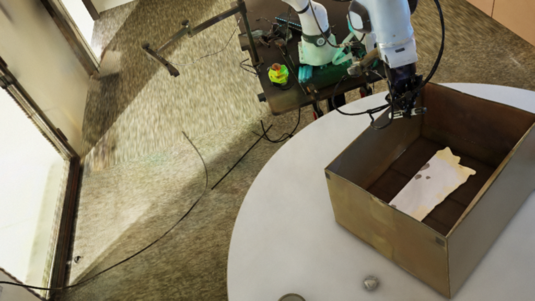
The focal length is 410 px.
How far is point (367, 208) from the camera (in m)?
1.085
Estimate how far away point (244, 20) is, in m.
1.843
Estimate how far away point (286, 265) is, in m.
1.245
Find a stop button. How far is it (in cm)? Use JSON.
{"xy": [282, 76], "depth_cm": 178.9}
